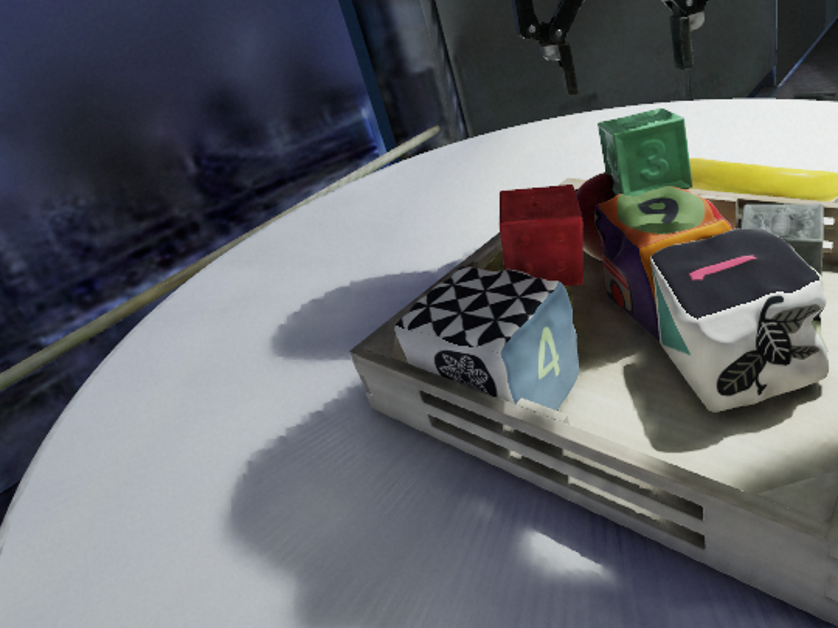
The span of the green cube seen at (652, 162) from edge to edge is 6.5cm.
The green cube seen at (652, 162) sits 44.5cm from the camera.
